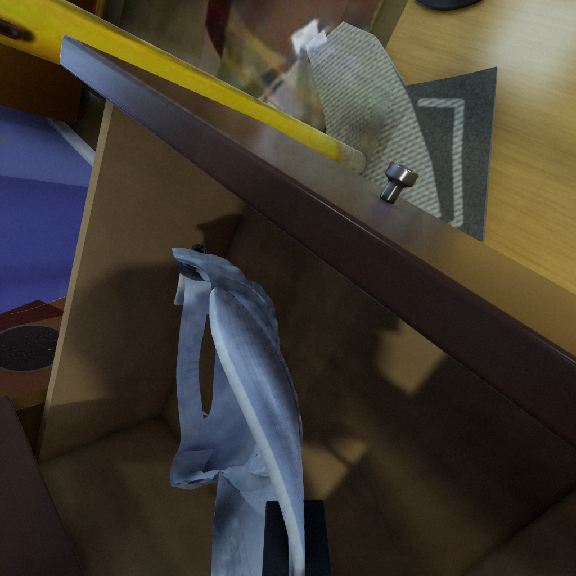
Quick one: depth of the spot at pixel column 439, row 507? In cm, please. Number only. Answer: 24.2
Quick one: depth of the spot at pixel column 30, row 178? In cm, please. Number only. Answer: 156.8
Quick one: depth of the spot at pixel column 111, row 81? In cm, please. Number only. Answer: 15.9
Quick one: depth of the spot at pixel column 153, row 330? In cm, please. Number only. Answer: 34.6
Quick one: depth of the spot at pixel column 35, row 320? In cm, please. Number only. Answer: 71.9
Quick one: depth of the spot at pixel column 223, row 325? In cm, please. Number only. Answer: 11.7
